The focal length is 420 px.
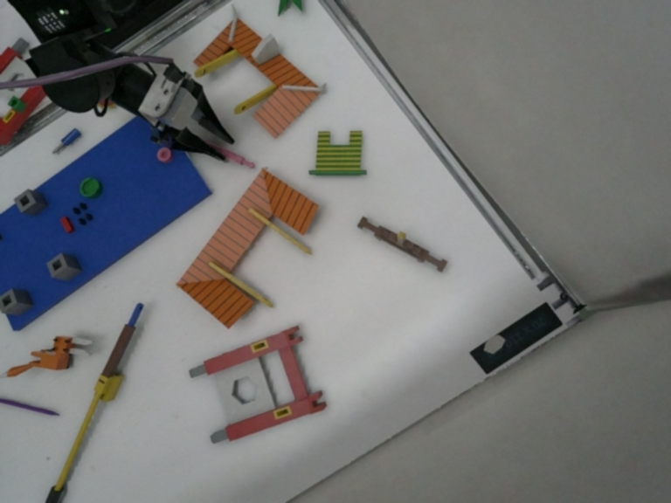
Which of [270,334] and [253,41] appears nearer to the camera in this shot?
[270,334]

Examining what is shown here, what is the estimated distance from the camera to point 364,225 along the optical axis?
583 millimetres

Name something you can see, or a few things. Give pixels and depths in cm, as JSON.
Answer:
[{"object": "roof", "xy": [208, 289], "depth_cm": 58.5}, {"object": "striped panel", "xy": [332, 164], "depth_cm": 62.1}, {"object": "pole", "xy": [108, 393], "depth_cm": 59.9}, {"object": "truss", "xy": [407, 248], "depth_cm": 55.6}]

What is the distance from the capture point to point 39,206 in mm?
662

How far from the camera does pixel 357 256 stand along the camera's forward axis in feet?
1.967

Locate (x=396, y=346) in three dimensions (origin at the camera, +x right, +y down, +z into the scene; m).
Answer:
(0.082, 0.128, 0.570)

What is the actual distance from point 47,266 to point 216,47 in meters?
0.434

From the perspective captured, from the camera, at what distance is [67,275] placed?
63.5 cm

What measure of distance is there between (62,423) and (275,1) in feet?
2.404

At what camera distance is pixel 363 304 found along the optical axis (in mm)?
587

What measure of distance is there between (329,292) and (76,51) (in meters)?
0.404

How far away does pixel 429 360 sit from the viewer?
0.561m

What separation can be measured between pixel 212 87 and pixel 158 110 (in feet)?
0.791

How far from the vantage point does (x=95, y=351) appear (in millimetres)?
633

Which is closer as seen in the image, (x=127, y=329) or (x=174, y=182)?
(x=127, y=329)

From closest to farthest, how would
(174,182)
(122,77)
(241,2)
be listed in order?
(122,77) < (174,182) < (241,2)

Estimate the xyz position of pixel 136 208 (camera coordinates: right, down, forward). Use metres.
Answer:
(-0.306, -0.067, 0.651)

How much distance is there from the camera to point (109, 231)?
2.134ft
